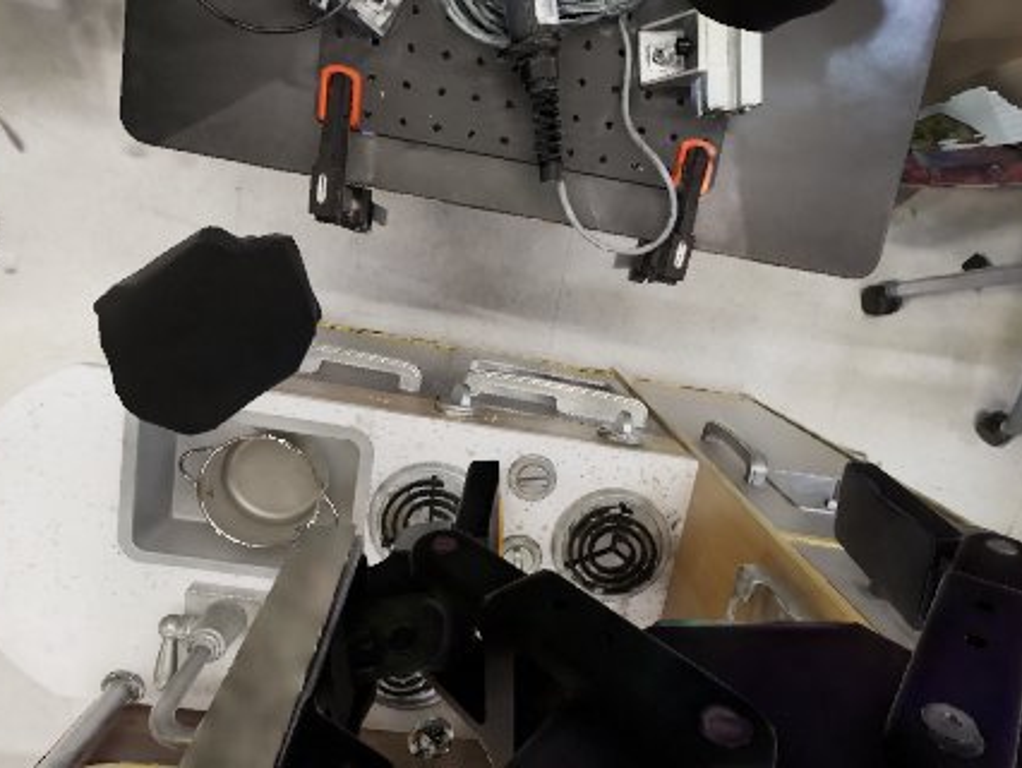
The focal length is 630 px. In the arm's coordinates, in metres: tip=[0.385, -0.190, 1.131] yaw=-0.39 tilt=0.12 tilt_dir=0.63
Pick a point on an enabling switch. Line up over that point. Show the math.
Enabling switch: at (540, 18)
Where the gripper would land: (522, 281)
Offset right in the picture ~ -0.015 m, ignoring height (the point only appears right of the landing spot because of the viewpoint)
Offset up in the picture ~ 0.209 m
Picture right, in the arm's axes = (cos(yaw), sin(yaw)) = (cos(-0.39), sin(-0.39)) = (0.925, -0.380)
Picture up, in the arm's axes = (-sin(yaw), cos(yaw)) = (0.380, 0.925)
Move = offset right * picture right + offset up * picture up = -0.015 * (0.925, -0.380) + 0.209 * (0.380, 0.925) = (0.066, 0.199) m
New position = tip + move = (0.385, -0.190) + (0.066, 0.199) = (0.451, 0.009) m
Distance to move = sqrt(0.066**2 + 0.199**2) = 0.210 m
Already lined up (within 0.02 m)? 0.210 >= 0.02, so no
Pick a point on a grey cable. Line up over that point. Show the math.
Grey cable: at (588, 6)
Where the gripper would land: (522, 281)
Offset right in the picture ~ 0.019 m
Offset up in the picture ~ 0.224 m
Picture right, in the arm's axes = (cos(yaw), sin(yaw)) = (cos(-0.39), sin(-0.39)) = (0.925, -0.380)
Picture up, in the arm's axes = (-sin(yaw), cos(yaw)) = (0.380, 0.925)
Move = offset right * picture right + offset up * picture up = 0.019 * (0.925, -0.380) + 0.224 * (0.380, 0.925) = (0.103, 0.200) m
New position = tip + move = (0.385, -0.190) + (0.103, 0.200) = (0.488, 0.010) m
Distance to move = sqrt(0.103**2 + 0.200**2) = 0.225 m
Already lined up (within 0.02 m)? 0.225 >= 0.02, so no
